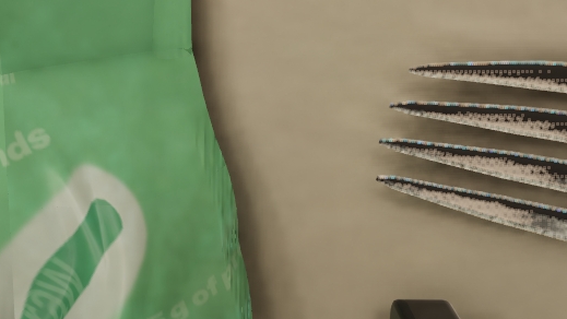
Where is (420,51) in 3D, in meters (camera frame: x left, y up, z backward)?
(-0.019, 0.015, -0.164)

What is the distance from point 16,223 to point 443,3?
0.064 metres

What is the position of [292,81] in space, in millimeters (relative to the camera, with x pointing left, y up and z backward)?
(-1, 11, -167)

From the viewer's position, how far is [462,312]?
0.175m

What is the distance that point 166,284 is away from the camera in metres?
0.145

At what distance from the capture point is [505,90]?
165 mm

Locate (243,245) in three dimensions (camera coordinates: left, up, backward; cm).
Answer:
(0.6, -1.3, -17.5)

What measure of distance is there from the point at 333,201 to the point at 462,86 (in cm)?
2.5

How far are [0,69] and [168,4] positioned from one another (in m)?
0.025

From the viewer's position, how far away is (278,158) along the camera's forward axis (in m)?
0.171

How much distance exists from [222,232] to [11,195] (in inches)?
1.12

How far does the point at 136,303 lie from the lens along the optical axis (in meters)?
0.141

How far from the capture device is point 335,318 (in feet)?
0.580

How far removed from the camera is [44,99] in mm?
144

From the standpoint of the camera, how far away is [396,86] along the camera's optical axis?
166 mm

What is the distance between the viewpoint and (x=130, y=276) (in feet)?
0.464

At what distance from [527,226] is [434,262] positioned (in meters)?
0.015
